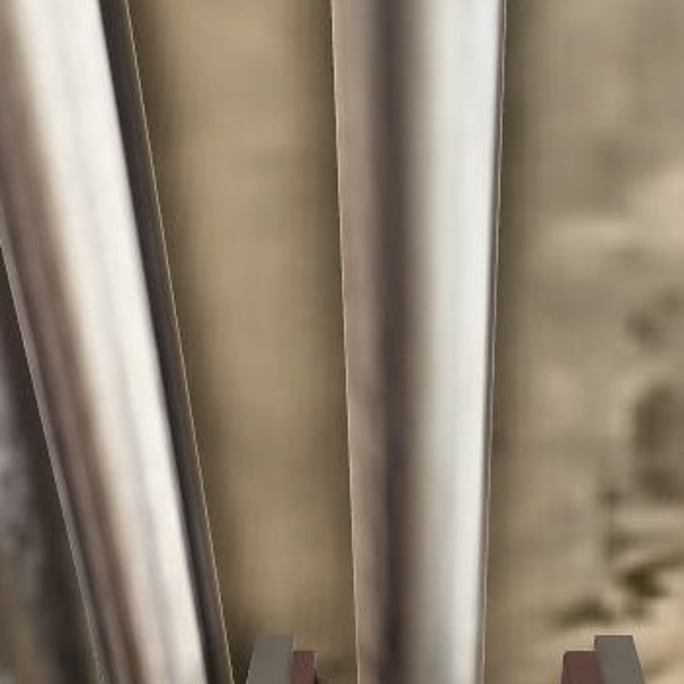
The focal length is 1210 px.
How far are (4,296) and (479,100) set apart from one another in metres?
0.041

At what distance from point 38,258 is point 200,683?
46mm

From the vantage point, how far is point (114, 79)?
0.087m

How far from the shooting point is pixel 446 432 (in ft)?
0.318

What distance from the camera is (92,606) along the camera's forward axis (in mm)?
110

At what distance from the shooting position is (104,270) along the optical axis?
0.301 ft

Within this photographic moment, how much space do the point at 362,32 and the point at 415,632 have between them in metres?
0.054

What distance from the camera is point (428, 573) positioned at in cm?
10.4

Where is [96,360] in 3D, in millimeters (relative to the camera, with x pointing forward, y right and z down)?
(95, -19, 1)

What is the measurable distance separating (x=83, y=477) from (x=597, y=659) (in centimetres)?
4.9

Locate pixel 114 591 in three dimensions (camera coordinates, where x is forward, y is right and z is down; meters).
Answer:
(0.107, -0.020, 0.022)

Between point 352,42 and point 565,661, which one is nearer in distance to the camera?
point 352,42

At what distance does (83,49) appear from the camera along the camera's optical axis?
0.084 metres

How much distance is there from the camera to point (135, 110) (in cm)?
9.0

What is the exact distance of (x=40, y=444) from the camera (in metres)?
0.105

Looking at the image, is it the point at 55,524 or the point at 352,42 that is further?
the point at 55,524

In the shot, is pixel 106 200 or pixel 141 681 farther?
pixel 141 681

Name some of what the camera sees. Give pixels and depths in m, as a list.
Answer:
- silver metal rod (417,106): 0.083 m
